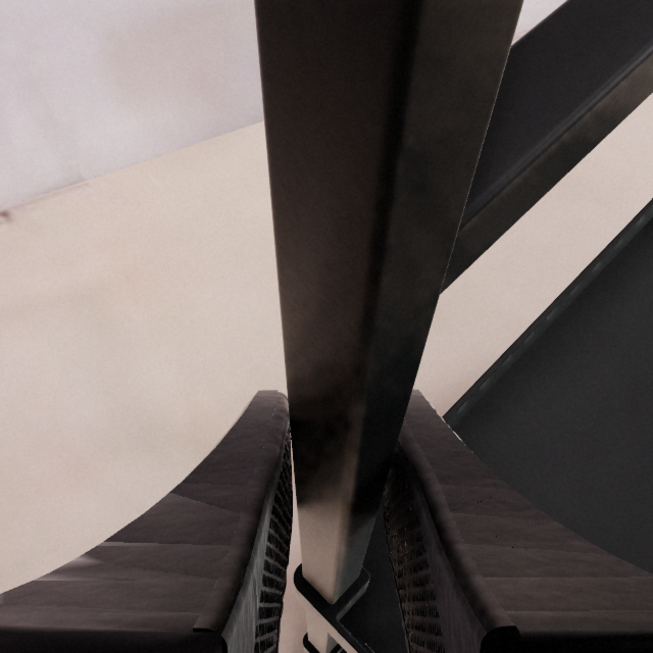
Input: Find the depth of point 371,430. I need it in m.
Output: Around 0.078 metres
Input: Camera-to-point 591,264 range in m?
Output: Around 0.223 metres
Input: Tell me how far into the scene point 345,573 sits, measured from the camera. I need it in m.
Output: Around 0.153 metres
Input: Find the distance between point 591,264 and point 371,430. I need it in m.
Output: Around 0.165 metres
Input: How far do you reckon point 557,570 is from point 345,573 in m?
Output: Around 0.093 metres
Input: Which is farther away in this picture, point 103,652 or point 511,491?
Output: Point 511,491
